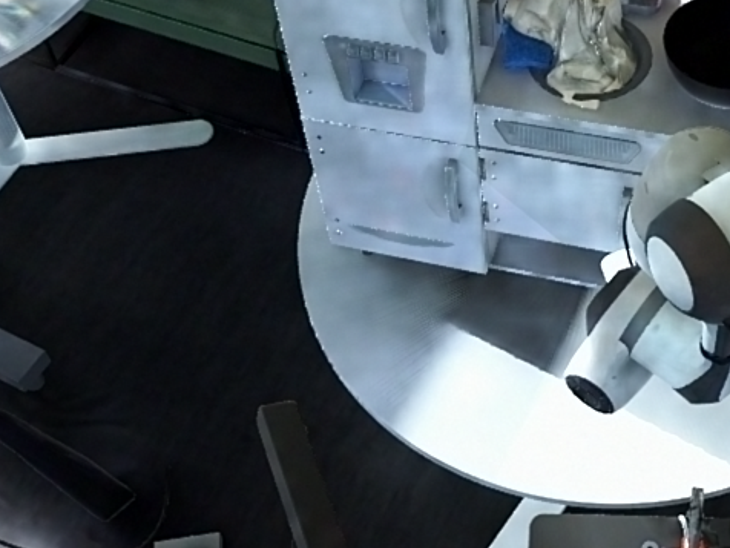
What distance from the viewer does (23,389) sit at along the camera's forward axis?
2.927m

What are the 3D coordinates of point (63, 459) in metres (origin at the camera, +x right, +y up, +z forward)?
(-0.612, -0.377, 2.764)

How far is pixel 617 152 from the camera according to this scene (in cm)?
171.7

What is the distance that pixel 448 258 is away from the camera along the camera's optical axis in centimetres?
203.5

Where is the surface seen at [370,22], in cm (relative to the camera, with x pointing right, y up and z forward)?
(0.7, 31.4, 166.7)

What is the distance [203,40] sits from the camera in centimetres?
313.3

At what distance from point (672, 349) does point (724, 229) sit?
1.317 feet

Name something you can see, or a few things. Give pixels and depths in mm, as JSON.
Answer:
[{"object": "beige cloth", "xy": [574, 33], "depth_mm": 1718}]

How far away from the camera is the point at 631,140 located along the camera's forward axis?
5.549 feet

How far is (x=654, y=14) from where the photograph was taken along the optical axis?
5.833 feet

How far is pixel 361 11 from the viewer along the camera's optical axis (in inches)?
65.21

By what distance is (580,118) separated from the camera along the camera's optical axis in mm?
1686
